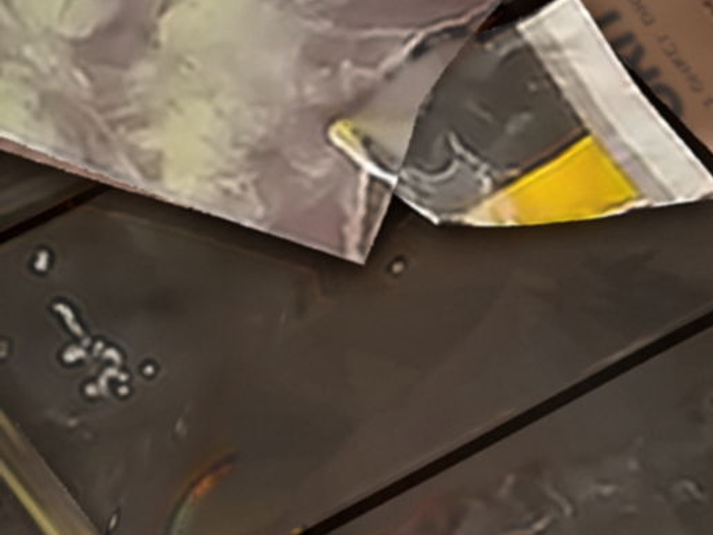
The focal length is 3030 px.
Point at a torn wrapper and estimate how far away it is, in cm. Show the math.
Location: (563, 151)
Endpoints: (456, 225), (638, 88)
Size in the image = √((638 - 456)² + (225 - 88)²) = 228 px
Real size ≈ 5.7 cm
Depth = focal length × real size / size in the image = 3030 × 5.7 / 228 = 75.8 cm
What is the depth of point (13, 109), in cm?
73.5
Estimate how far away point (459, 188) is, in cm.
73.2
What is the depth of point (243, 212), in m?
0.727
